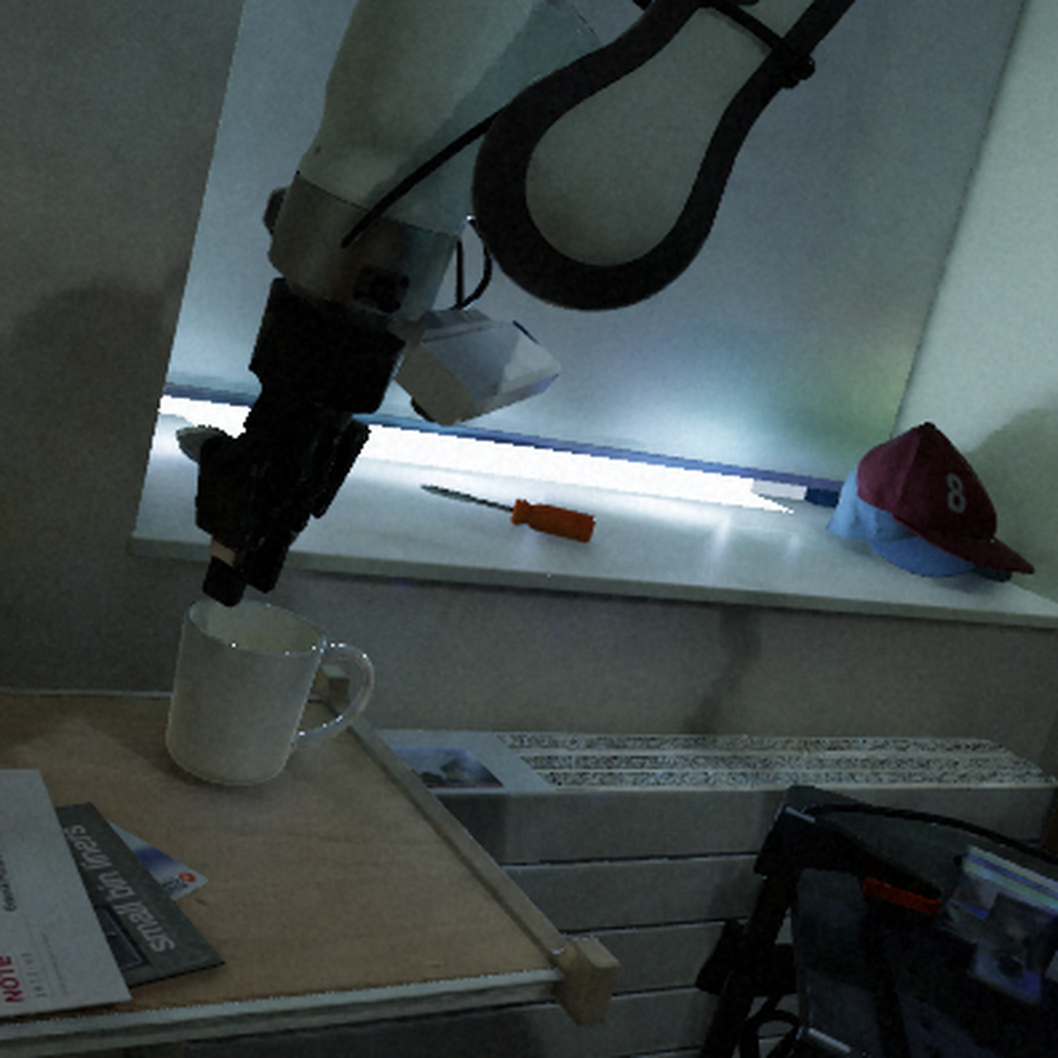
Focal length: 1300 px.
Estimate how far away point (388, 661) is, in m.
1.18
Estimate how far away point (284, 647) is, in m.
0.88
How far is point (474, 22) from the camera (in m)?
0.58
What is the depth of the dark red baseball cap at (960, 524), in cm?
170.2
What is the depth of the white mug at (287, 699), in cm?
85.7
